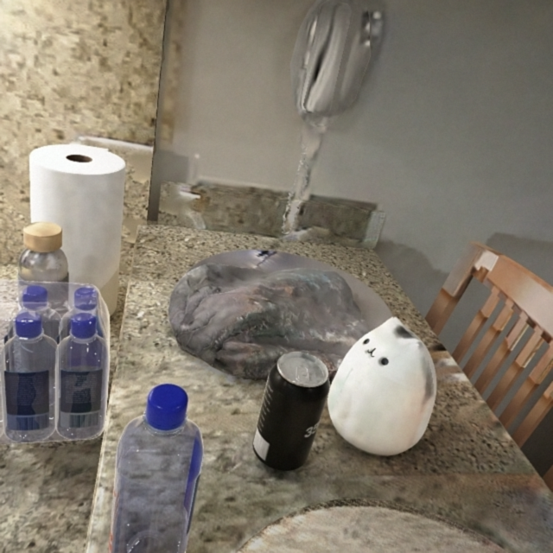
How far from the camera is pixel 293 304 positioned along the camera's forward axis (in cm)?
73.6

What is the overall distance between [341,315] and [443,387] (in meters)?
0.186

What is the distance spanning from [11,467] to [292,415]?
0.376 metres

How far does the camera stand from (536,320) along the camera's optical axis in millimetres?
906

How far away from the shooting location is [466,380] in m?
0.783

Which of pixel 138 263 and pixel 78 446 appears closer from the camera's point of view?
pixel 78 446

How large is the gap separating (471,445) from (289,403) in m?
0.295

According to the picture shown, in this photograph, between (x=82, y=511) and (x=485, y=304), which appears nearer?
(x=82, y=511)

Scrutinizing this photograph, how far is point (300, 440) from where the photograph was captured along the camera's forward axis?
53.2 cm

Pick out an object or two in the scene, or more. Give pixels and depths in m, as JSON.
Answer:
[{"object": "blue capped water bottle", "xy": [162, 520], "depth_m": 0.387}, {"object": "chair", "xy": [483, 265], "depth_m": 1.047}, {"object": "black drink can", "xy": [295, 416], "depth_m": 0.514}]

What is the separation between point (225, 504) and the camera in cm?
50.9

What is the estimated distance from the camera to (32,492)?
0.609 meters

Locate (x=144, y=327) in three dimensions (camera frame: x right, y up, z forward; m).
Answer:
(-0.190, -0.073, 0.739)

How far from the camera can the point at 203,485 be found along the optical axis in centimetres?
52.3

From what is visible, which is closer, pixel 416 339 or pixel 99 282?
pixel 416 339

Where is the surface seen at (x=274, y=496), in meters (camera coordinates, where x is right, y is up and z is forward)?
(-0.002, -0.227, 0.529)

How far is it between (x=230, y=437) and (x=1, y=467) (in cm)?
29.3

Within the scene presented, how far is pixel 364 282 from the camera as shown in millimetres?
1010
